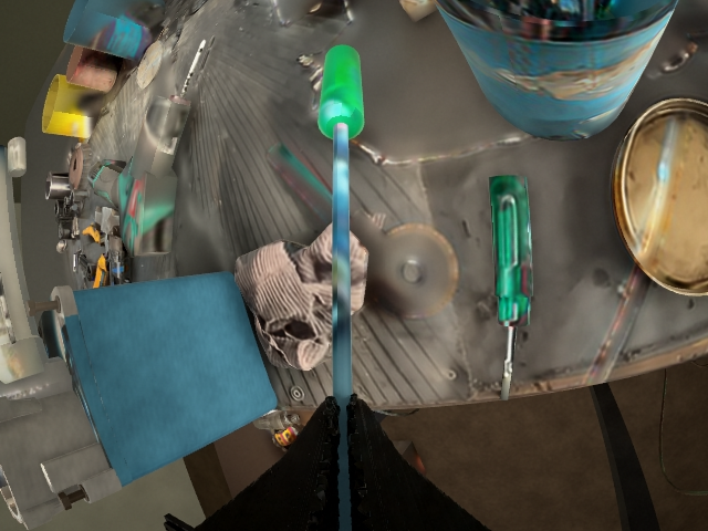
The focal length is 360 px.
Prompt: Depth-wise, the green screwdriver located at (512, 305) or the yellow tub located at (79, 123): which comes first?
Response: The green screwdriver is closer.

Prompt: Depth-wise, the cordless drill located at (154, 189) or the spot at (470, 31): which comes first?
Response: The spot at (470, 31) is closer.

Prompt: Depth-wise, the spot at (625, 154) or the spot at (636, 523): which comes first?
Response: The spot at (625, 154) is closer.

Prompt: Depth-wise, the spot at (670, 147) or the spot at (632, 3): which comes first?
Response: The spot at (632, 3) is closer.

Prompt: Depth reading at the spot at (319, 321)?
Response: It's about 243 millimetres away.

